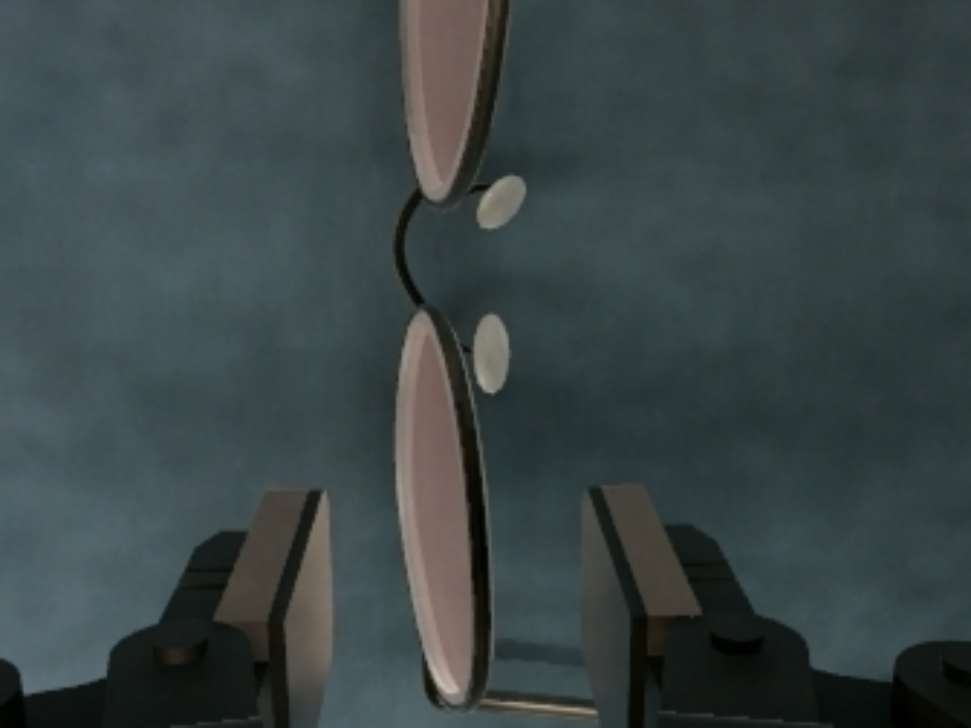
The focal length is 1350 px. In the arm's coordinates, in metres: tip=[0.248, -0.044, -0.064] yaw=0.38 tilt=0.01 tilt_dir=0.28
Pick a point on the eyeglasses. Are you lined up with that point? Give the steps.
Eyeglasses: pixel (446, 587)
Where the gripper would land: (455, 549)
Offset right in the picture ≈ -0.002 m
Offset up in the picture ≈ -0.007 m
Picture right, in the arm's axes = (cos(yaw), sin(yaw)) = (cos(0.38), sin(0.38)) = (0.929, 0.371)
Picture up, in the arm's axes = (-sin(yaw), cos(yaw)) = (-0.371, 0.929)
Move = offset right × picture right + offset up × picture up = -0.002 × (0.929, 0.371) + (-0.007) × (-0.371, 0.929) = (0.001, -0.007) m
New position = tip + move = (0.248, -0.044) + (0.001, -0.007) = (0.249, -0.051) m
Distance to move = √(0.001² + (-0.007)²) = 0.007 m
Lined up (within 0.02 m)? 0.007 < 0.02, so yes
